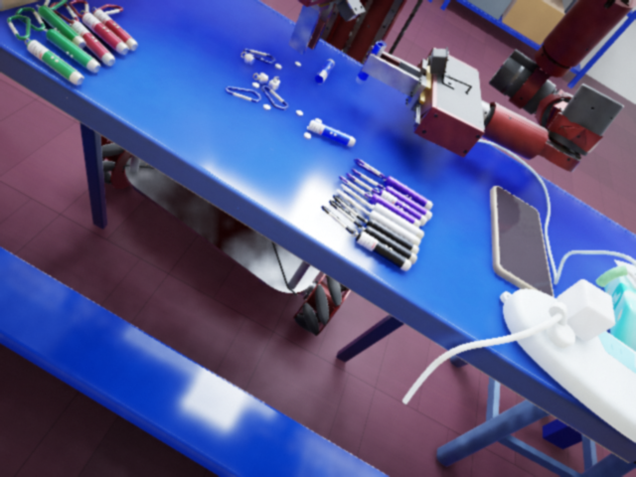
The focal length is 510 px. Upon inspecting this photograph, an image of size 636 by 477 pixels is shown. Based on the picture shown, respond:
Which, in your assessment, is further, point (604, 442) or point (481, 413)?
point (481, 413)

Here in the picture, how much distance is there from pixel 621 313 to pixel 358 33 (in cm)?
91.1

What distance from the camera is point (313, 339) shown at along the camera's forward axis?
4.341 feet

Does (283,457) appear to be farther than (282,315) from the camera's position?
No

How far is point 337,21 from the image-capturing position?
1.23 m

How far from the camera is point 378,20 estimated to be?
120.2cm

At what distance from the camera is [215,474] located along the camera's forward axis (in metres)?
1.02

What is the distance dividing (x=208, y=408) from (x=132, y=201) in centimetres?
62.8

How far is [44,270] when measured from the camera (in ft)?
3.75

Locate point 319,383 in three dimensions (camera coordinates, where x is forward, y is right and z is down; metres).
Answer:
(1.250, 0.004, 0.356)

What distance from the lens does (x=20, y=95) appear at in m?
1.43

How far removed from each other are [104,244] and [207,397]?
0.48 metres

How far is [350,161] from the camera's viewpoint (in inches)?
24.56

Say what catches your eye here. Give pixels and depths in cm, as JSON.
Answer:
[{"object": "black pen light", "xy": [403, 263], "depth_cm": 53.0}, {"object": "light blue stool", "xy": [463, 444], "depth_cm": 118.7}, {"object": "phone", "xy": [526, 238], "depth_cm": 65.7}, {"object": "red pen light", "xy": [98, 49], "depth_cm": 54.4}]

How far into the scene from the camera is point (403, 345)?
1.43 metres

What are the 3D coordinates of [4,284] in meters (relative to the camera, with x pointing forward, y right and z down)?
(0.998, -0.616, 0.091)

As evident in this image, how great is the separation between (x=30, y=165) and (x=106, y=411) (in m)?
0.68

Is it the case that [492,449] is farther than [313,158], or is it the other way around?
[492,449]
